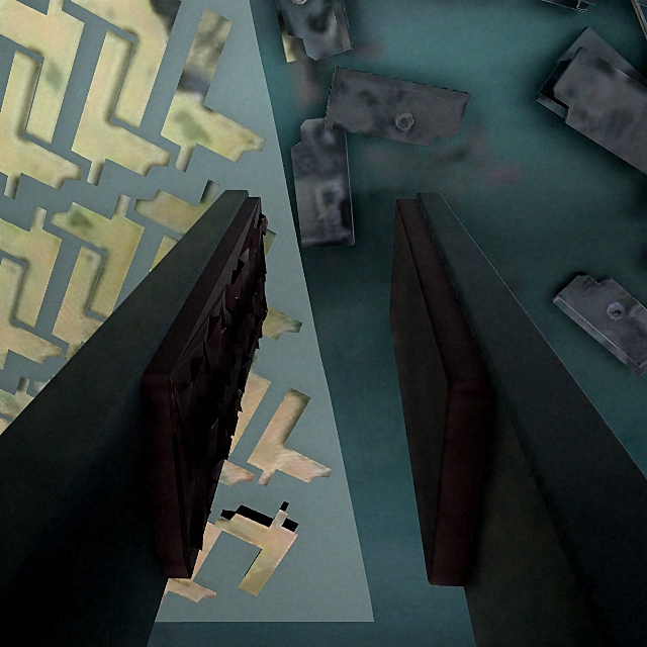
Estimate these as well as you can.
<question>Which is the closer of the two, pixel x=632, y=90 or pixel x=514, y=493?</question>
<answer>pixel x=514, y=493</answer>
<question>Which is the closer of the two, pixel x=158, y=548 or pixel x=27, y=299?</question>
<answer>pixel x=158, y=548</answer>
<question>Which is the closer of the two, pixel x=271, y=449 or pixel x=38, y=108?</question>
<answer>pixel x=38, y=108</answer>
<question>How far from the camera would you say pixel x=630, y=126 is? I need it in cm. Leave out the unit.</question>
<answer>9</answer>
